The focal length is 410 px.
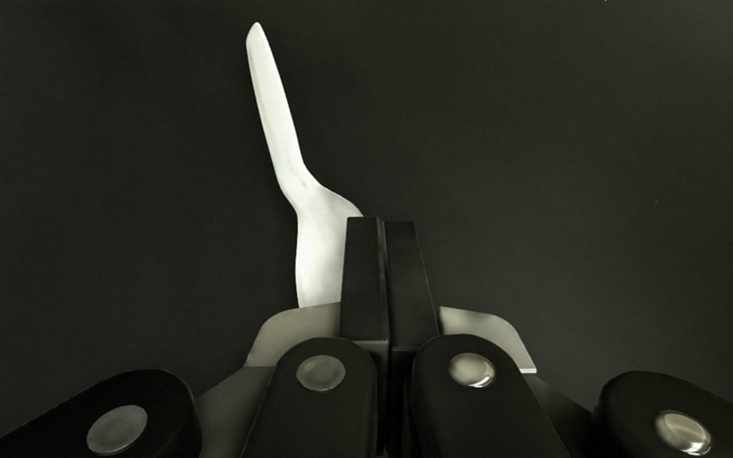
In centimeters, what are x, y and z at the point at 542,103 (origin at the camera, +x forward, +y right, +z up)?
(14.9, 6.5, 4.6)

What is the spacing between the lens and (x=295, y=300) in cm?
11.4

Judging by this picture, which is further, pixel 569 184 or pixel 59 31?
pixel 59 31

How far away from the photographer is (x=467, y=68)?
15.7cm

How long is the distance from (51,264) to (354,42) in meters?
0.130

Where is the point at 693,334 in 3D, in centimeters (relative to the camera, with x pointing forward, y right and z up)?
(11.1, 8.9, -2.9)

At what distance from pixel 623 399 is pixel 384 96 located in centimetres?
12.9

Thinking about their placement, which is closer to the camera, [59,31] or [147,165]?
[147,165]

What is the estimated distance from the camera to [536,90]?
15.2 centimetres

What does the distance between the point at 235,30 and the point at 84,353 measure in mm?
130

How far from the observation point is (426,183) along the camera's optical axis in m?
0.133

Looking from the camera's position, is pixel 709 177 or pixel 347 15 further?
pixel 347 15

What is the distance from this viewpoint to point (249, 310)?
0.371 feet

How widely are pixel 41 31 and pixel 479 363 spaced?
21.1 centimetres

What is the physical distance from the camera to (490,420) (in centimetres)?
3.7

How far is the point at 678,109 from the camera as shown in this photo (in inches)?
5.84

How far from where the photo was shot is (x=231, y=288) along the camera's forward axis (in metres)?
0.116
